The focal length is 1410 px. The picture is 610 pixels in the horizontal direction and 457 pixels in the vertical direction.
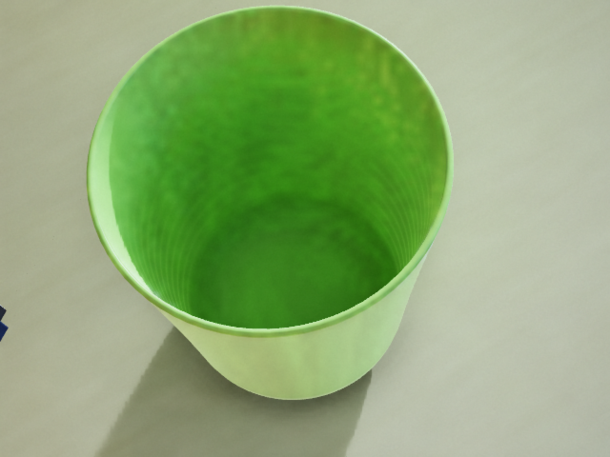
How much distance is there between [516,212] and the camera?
379 millimetres

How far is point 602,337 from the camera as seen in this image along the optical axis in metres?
0.364

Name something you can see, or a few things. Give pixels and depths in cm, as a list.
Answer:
- green plastic cup (313, 174): 36.3 cm

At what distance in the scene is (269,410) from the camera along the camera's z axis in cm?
36.2

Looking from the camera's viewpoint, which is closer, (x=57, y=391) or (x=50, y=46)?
(x=57, y=391)

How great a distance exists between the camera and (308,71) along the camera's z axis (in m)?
0.325

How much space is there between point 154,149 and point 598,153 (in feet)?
0.425

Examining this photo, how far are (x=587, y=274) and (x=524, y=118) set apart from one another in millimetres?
49

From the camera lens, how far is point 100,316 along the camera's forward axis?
375 millimetres

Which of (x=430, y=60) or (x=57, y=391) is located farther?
(x=430, y=60)

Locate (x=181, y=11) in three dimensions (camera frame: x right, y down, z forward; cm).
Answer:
(-3.6, -6.4, 41.2)

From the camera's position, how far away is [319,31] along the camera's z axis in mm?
312

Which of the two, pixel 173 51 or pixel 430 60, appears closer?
pixel 173 51

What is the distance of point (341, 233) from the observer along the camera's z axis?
375mm

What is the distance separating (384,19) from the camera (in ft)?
1.333

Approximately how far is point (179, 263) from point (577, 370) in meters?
0.105

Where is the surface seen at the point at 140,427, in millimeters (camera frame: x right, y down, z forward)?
(-42, 51, 362)

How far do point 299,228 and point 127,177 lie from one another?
7.4 cm
